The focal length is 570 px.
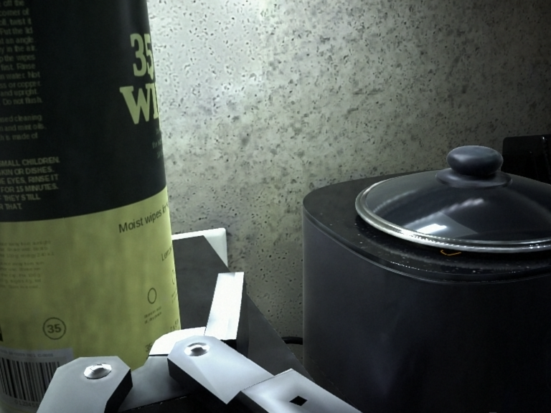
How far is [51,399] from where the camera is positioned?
0.325ft

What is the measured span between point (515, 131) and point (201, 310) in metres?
0.512

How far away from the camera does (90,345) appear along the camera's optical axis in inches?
8.84

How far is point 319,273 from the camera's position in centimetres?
50.1

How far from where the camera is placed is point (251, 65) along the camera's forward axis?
0.575 meters

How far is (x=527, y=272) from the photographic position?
387 millimetres

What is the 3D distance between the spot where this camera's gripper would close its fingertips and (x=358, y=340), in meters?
0.296

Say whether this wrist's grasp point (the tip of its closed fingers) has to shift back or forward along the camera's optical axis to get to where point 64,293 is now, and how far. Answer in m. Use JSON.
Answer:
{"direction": "forward", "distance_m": 0.046}

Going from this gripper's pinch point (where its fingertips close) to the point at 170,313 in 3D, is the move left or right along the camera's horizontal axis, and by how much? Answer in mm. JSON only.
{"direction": "left", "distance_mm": 82}

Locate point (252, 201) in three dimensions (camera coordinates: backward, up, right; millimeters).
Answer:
(-609, 6, -24)

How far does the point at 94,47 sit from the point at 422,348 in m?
0.306

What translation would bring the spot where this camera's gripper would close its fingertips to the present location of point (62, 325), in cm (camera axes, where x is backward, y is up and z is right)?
(-4.9, -2.3, -11.7)

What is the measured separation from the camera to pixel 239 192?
601mm

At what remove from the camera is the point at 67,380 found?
104 mm

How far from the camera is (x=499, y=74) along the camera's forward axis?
0.687 m

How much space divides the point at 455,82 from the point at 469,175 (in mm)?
235

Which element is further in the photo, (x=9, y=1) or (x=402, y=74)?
(x=402, y=74)

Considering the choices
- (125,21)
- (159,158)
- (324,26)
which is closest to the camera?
(125,21)

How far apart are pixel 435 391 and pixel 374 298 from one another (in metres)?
0.077

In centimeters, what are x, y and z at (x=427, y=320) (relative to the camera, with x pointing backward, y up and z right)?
(-39.8, -7.9, 10.6)

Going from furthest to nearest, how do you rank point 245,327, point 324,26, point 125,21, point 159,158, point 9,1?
point 324,26
point 159,158
point 125,21
point 9,1
point 245,327

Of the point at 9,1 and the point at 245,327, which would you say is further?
the point at 9,1

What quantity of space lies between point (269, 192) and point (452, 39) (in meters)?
0.275

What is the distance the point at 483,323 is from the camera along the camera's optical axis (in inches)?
15.35

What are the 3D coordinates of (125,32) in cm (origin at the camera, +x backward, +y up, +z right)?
(-21.2, 6.5, -5.6)

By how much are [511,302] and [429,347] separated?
64 mm
